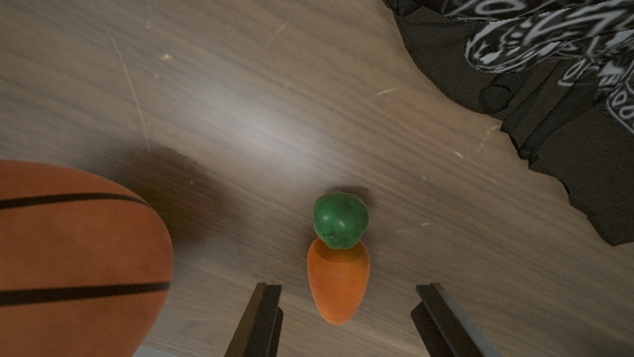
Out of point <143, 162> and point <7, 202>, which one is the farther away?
point <143, 162>
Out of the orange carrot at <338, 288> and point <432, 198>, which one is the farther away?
point <432, 198>
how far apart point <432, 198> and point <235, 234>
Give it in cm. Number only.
14.5
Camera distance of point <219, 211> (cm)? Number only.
13.3
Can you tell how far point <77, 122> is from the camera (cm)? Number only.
11.4
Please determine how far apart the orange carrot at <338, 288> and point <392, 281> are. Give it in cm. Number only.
7.5
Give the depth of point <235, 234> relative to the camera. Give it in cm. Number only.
13.8
